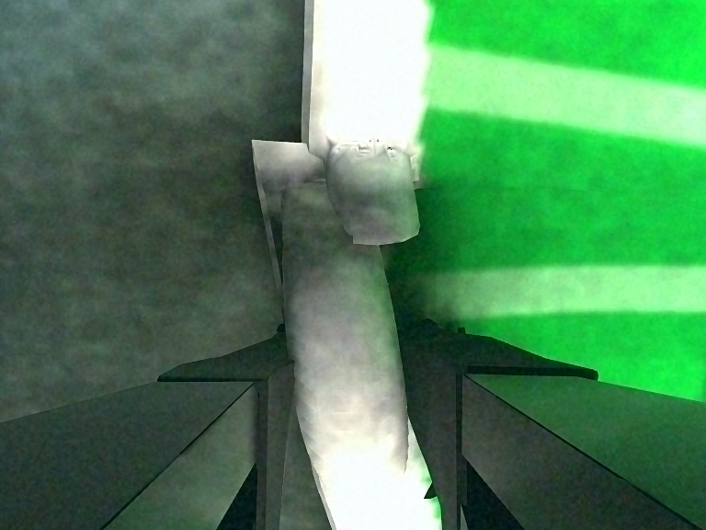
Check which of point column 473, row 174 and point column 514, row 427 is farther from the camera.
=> Point column 473, row 174.
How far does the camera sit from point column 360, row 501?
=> 9.9 centimeters.
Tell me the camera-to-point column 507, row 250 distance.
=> 10.4 centimeters.
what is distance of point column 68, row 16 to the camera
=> 10.3 centimeters.
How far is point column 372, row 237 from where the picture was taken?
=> 8.6 centimeters.
